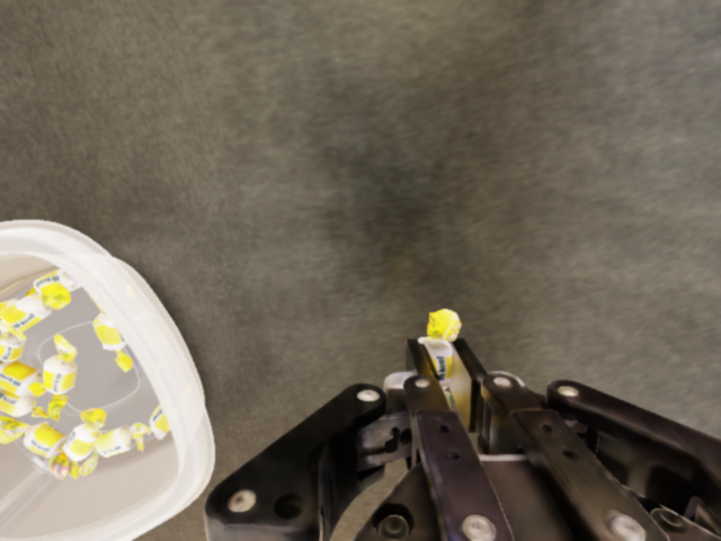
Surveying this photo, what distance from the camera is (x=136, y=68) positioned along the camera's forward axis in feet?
0.663

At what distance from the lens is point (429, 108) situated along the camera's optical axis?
20.4cm

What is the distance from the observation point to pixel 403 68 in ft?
0.658

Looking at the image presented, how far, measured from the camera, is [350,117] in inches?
8.11

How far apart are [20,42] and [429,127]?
0.225m

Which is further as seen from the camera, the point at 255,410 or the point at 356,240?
the point at 255,410

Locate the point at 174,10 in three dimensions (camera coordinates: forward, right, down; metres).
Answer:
(0.196, -0.098, -0.136)

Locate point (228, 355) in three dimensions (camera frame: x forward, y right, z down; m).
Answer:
(0.236, -0.084, 0.054)

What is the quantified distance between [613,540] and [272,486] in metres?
0.063

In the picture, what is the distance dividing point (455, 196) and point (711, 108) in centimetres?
14.4

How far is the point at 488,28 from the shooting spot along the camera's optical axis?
0.196 m

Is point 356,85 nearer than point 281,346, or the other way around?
point 356,85

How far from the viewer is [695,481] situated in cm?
8.4

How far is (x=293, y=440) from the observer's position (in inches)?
3.70

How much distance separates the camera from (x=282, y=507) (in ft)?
0.241

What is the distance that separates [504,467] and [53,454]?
28.2cm

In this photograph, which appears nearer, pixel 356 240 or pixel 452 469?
pixel 452 469

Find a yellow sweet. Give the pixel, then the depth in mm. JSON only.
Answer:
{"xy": [19, 375], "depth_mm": 228}
